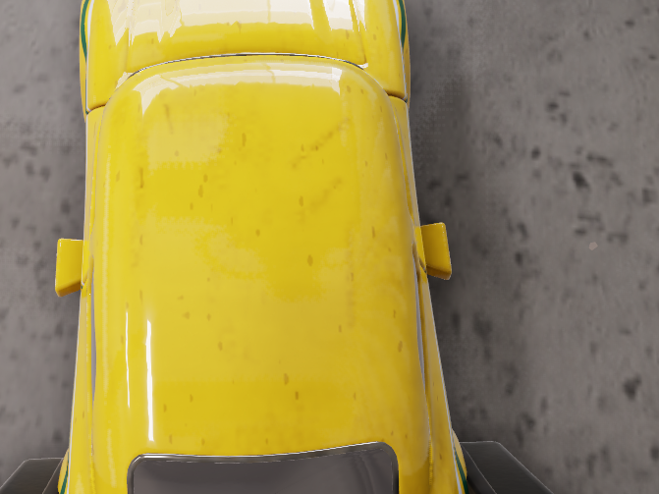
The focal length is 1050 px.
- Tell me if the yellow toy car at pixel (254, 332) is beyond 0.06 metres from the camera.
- Yes
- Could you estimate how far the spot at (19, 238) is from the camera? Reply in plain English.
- Somewhere near 0.147 metres.
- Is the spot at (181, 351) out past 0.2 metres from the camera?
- No
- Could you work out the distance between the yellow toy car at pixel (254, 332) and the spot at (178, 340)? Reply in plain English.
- Approximately 0.007 metres.
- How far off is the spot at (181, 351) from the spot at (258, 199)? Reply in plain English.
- Somewhere around 0.017 metres.
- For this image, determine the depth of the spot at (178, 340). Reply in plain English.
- Looks like 0.100 metres.
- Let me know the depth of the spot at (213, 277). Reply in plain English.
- 0.101 metres from the camera.
